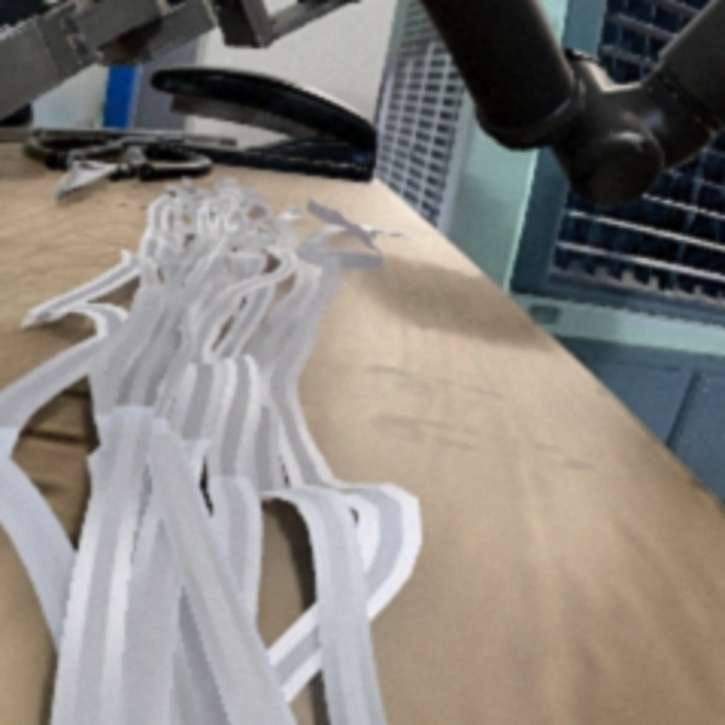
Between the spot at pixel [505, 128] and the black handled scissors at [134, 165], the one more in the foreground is the black handled scissors at [134, 165].
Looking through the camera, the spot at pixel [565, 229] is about 1.27 m away.
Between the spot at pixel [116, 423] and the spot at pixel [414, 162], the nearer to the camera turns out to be the spot at pixel [116, 423].
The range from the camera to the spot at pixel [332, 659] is 0.06 m.
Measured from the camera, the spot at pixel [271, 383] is 0.13 m away.
